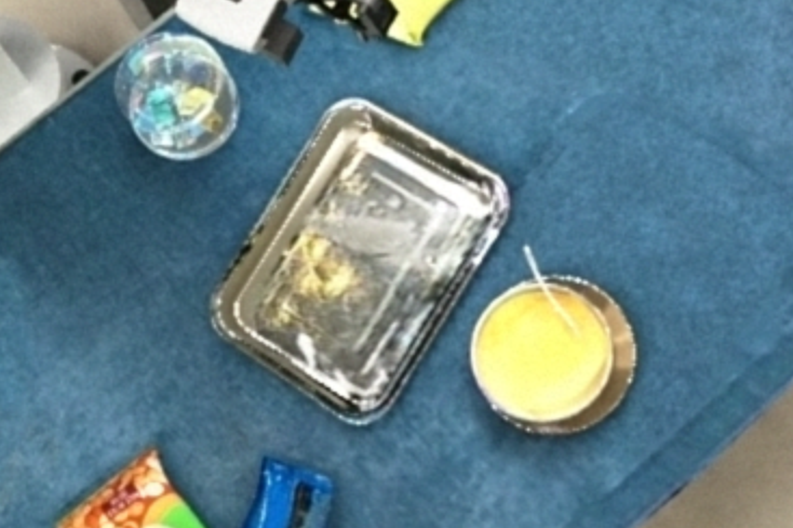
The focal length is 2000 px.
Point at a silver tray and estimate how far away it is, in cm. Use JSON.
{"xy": [381, 241], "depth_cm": 180.2}
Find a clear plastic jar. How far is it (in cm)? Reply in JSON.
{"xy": [182, 111], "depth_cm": 177.0}
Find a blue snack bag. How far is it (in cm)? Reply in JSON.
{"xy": [294, 522], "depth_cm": 170.5}
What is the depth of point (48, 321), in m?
1.791
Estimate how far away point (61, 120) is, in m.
1.843
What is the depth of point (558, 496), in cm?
173.6
